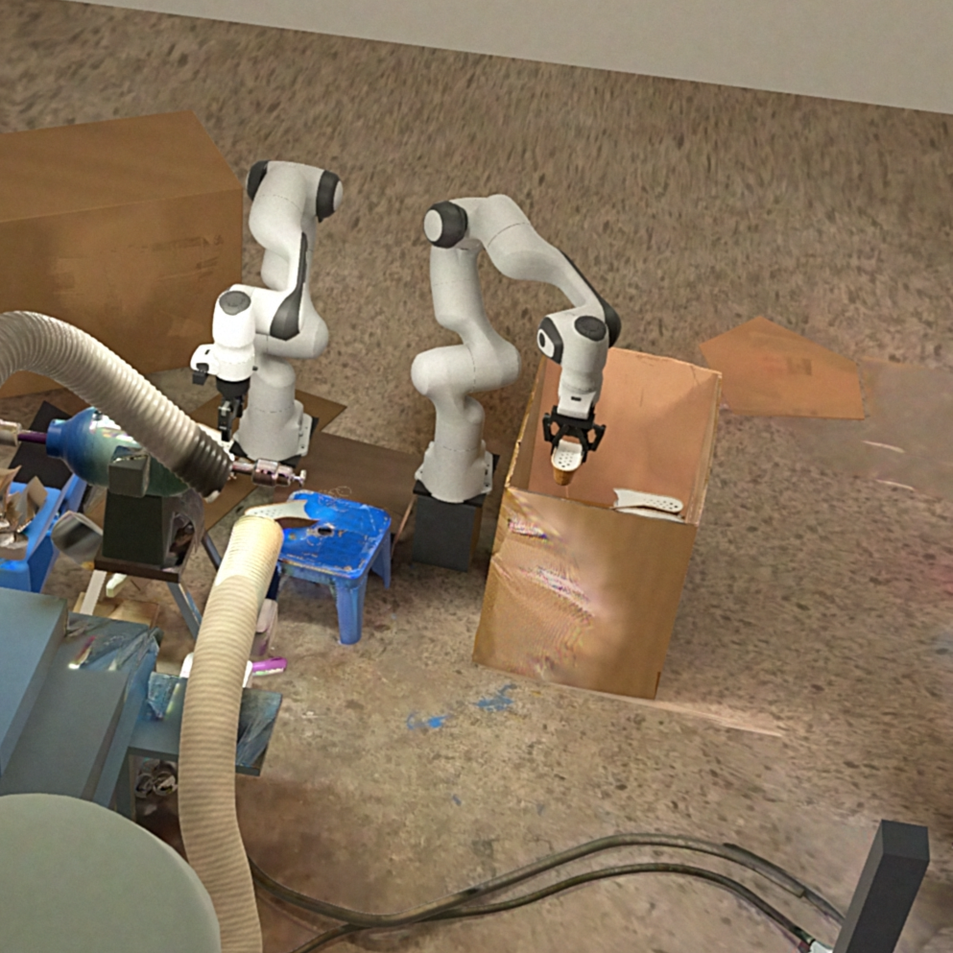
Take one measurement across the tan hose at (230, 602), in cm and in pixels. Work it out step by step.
Real size ≈ 10.6 cm
Edge pixels: (209, 597), (260, 611)
Size in pixels = √((260 - 209)² + (611 - 597)²) = 53 px
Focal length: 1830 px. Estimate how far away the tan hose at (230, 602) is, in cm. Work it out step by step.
Distance = focal length · real size / size in pixels = 1830 · 10.6 / 53 = 366.0 cm
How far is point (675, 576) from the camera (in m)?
3.918
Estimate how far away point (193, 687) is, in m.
3.504
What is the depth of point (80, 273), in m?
4.736
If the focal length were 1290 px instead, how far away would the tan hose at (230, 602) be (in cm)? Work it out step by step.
Distance = focal length · real size / size in pixels = 1290 · 10.6 / 53 = 258.0 cm
